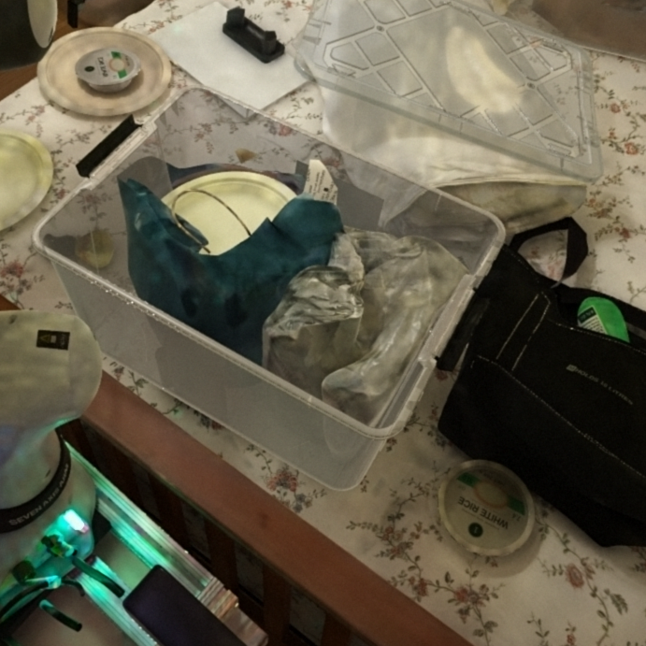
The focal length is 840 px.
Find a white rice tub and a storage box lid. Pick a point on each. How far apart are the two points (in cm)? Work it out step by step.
White rice tub: pixel (497, 513), depth ~ 109.5 cm
Storage box lid: pixel (364, 52), depth ~ 140.6 cm
Gap across the image ~ 68.0 cm
Depth gap = 140.6 - 109.5 = 31.1 cm
Straight-line distance = sqrt(gap across the image**2 + depth gap**2) = sqrt(68.0**2 + 31.1**2) = 74.8 cm
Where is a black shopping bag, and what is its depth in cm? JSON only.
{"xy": [611, 448], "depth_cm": 107.8}
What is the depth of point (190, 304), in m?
1.090
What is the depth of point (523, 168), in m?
1.367
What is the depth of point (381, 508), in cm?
115.5
